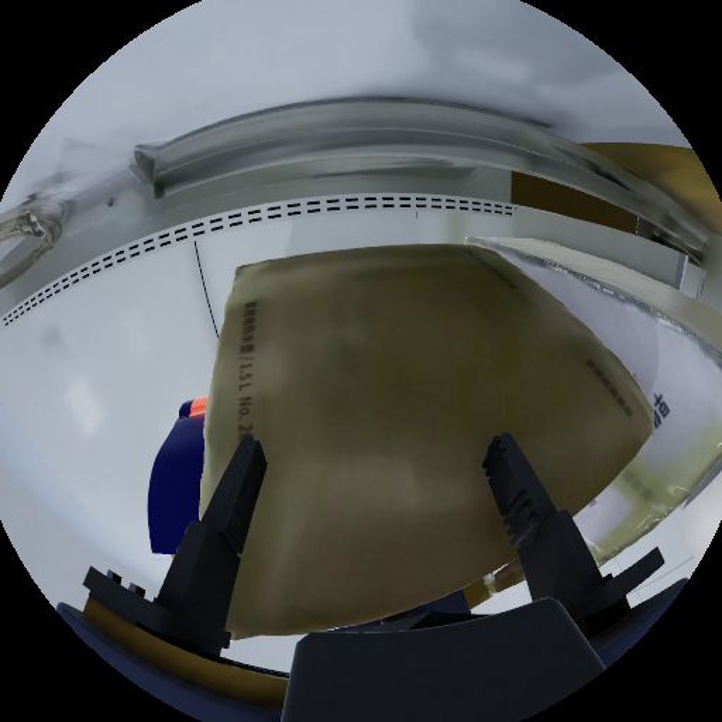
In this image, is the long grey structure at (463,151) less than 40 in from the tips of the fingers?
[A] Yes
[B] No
A
